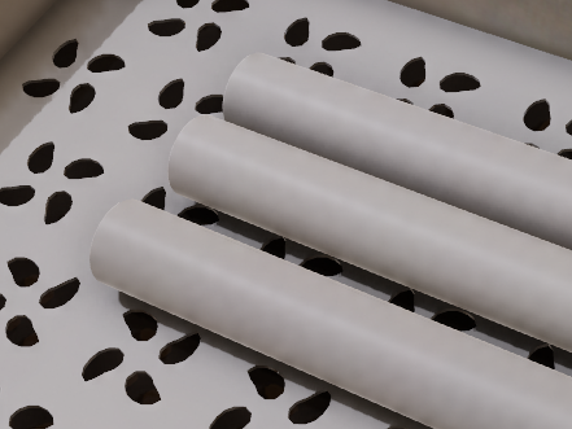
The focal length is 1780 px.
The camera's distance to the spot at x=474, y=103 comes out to 343 mm.
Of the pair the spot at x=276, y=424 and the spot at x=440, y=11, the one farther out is the spot at x=440, y=11.
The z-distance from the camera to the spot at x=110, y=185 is 348 mm.
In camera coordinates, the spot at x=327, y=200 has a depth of 314 mm.
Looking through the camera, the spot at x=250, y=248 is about 313 mm away.
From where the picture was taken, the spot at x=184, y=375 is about 316 mm away.
